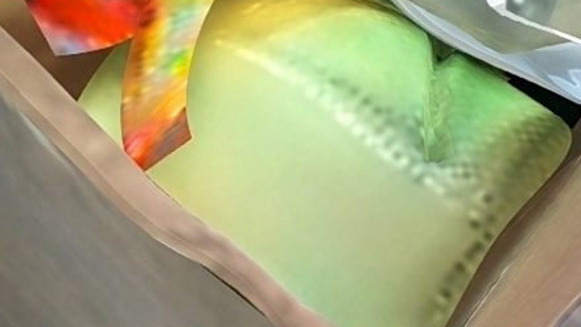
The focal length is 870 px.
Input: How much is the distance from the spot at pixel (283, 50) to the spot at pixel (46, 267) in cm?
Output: 9 cm.
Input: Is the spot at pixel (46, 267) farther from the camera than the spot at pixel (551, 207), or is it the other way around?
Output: The spot at pixel (551, 207).
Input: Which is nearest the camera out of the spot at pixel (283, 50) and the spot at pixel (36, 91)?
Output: The spot at pixel (36, 91).
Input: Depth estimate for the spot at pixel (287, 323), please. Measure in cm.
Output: 8 cm.
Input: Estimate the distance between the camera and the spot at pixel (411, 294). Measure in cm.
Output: 17 cm.
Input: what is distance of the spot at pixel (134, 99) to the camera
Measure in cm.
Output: 17 cm.
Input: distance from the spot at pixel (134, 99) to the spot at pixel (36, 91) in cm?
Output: 9 cm.
